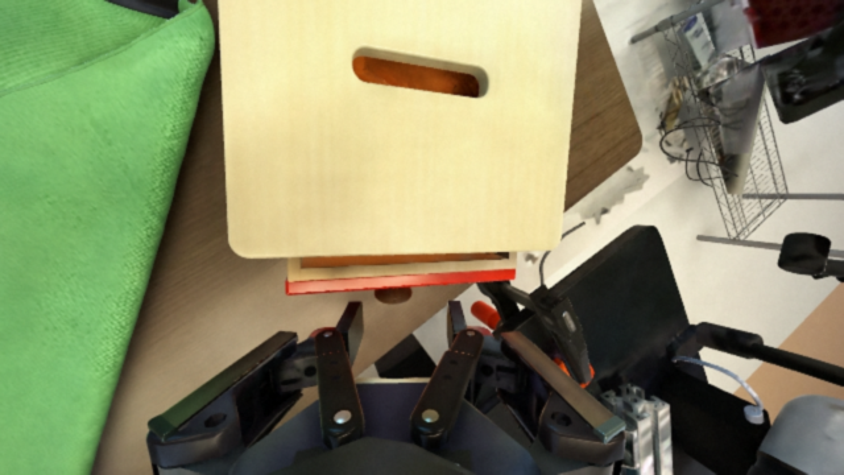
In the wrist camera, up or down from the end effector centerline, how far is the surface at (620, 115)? 0.13m up
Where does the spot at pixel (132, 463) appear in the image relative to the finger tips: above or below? Below
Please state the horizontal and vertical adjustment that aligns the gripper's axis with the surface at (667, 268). 0.27m right, then 0.02m down
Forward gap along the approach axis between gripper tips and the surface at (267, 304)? 0.03m
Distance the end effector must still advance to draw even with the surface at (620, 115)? 0.14m
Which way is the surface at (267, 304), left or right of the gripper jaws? Left
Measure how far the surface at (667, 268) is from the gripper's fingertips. 0.30m
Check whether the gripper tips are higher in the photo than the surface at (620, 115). No
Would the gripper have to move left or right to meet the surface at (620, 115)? Right
